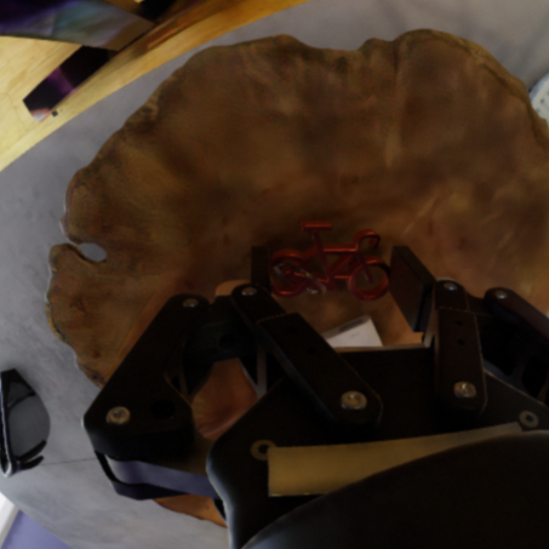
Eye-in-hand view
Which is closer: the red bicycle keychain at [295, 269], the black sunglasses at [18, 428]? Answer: red bicycle keychain
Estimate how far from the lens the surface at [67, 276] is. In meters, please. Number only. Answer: 0.14
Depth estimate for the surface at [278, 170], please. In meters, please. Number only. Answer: 0.15
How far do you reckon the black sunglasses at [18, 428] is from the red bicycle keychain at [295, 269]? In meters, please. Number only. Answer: 0.24
